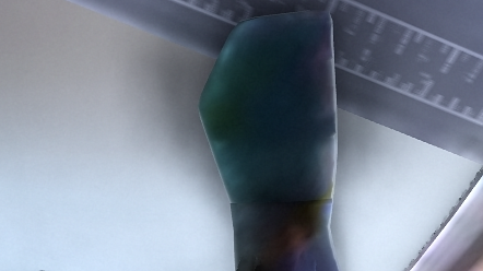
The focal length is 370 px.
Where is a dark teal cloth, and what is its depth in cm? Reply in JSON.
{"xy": [272, 79], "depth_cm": 14.4}
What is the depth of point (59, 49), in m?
0.16
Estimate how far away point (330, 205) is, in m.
0.17
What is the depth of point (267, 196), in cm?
16.5
